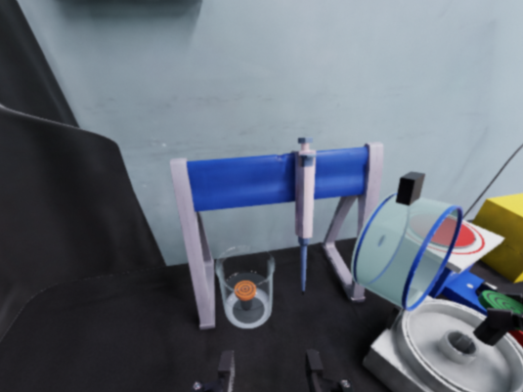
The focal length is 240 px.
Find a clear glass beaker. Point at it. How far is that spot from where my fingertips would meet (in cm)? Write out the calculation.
Where the fingertips would meet: at (269, 365), depth ≈ 16.7 cm
Clear glass beaker: at (249, 279), depth ≈ 44.0 cm
Forward = object depth − fingertip depth = 44.0 − 16.7 = 27.3 cm
Right of the fingertips ≈ -2.1 cm
Down from the fingertips ≈ -0.5 cm
Straight-line distance = √(forward² + right² + down²) = √(27.3² + (-2.1)² + (-0.5)²) = 27.4 cm
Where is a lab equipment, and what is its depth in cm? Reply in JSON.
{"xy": [402, 271], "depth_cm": 26.5}
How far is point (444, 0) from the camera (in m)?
0.599
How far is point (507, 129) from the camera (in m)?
0.872
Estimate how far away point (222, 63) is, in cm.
58.1
